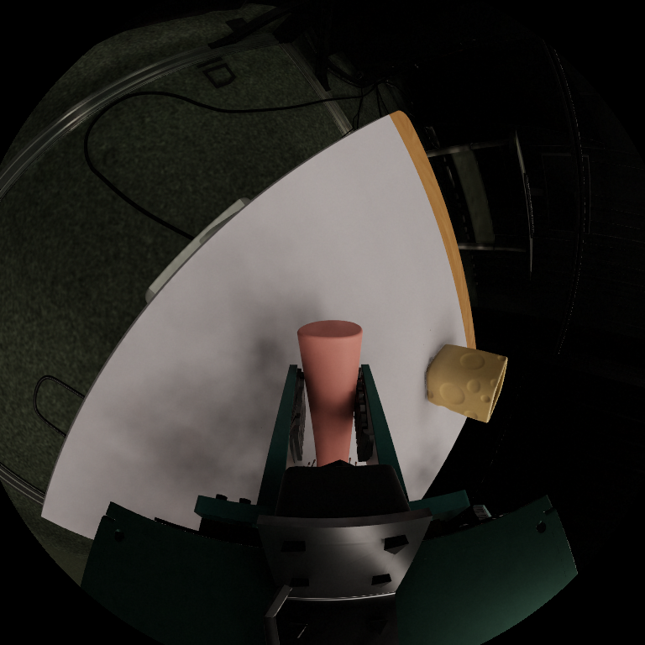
Is point (139, 250) further back in the scene than the beige ceramic cup at (452, 370)?
A) No
B) Yes
B

How much is the distance from the beige ceramic cup at (452, 370) to the pink hairbrush at (332, 423)?
A) 15cm
B) 25cm
B

Let me know the depth of point (329, 168).
A) 17cm
B) 124cm
C) 33cm
D) 64cm
A

Point (218, 434) or the pink hairbrush at (332, 423), which one's closer?
A) point (218, 434)
B) the pink hairbrush at (332, 423)
B

What's the distance from my viewpoint to point (448, 245)?
A) 13cm
B) 38cm
C) 22cm
B

Point (448, 245) and point (188, 443): distance?
A) 63cm
B) 32cm
C) 45cm
C

Give me the depth of point (516, 359).
A) 273cm
B) 144cm
B

